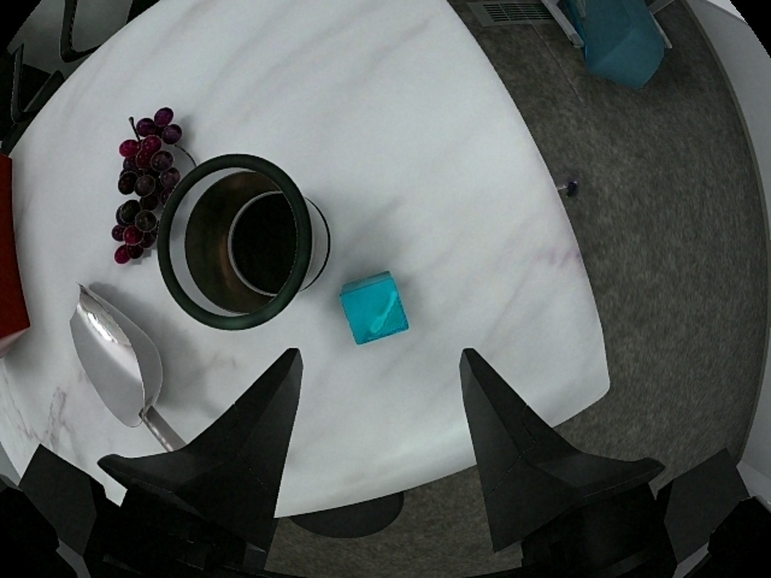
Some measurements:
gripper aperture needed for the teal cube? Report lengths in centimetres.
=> about 3.8 cm
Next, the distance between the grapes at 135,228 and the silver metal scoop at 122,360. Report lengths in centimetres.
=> about 15.1 cm
